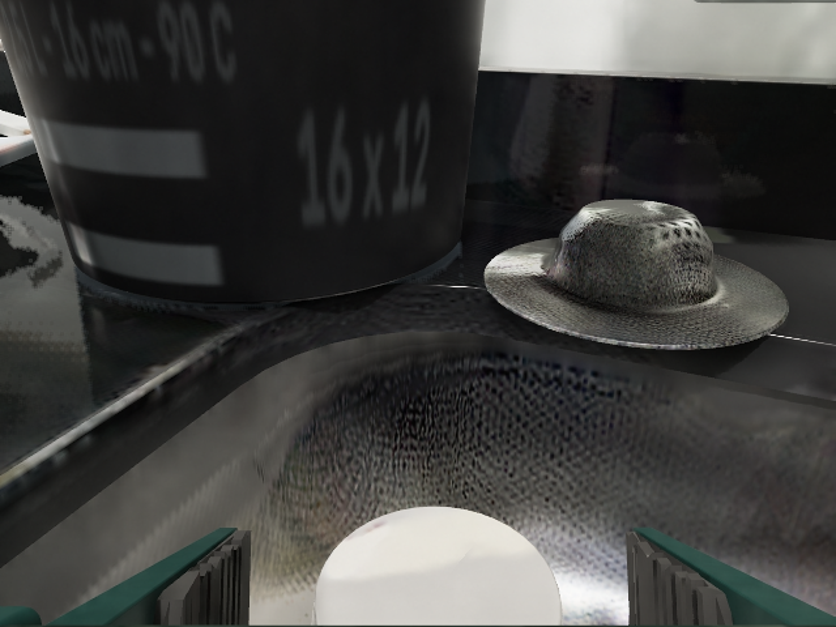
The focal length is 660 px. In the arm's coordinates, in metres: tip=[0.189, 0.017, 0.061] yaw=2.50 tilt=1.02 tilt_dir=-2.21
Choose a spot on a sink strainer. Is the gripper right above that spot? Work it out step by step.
Sink strainer: pixel (574, 282)
Where the gripper would land: below the image
Offset right in the image ≈ 0.043 m
Offset up in the image ≈ 0.082 m
Image right, in the arm's axes = (cos(yaw), sin(yaw)) = (cos(2.50), sin(2.50)) = (-0.801, 0.598)
Image up, in the arm's axes = (-sin(yaw), cos(yaw)) = (-0.598, -0.801)
Move = offset right × image right + offset up × image up = 0.043 × (-0.801, 0.598) + 0.082 × (-0.598, -0.801) = (-0.083, -0.040) m
Goal = tip + move = (0.189, 0.017) + (-0.083, -0.040) = (0.106, -0.023) m
Length of the move = √((-0.083)² + (-0.040)²) = 0.092 m
Lined up (within 0.02 m)? 0.092 ≥ 0.02, so no
